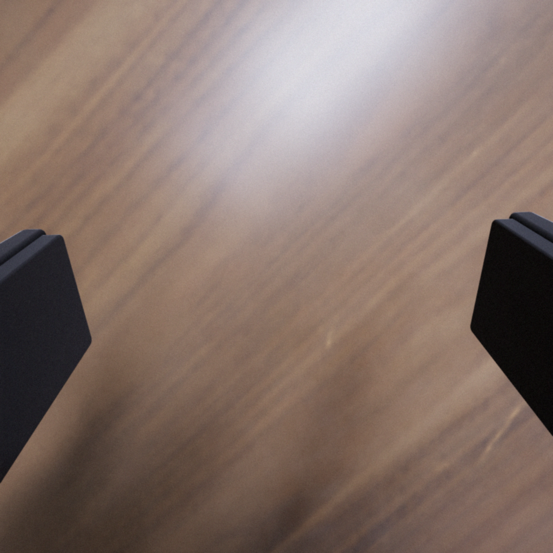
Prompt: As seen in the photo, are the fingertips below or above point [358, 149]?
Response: The fingertips appear below point [358, 149] in the photo.

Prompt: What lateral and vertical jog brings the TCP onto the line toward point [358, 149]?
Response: Shift 28 mm to the right and 11 mm up.

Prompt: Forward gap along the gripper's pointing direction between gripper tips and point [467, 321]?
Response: 55 mm from the fingertips.

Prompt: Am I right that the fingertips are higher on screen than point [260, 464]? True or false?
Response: True.

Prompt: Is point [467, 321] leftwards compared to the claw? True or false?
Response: false

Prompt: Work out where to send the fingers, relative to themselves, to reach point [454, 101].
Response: 59 mm to the right, 25 mm up and 81 mm forward in the gripper frame.

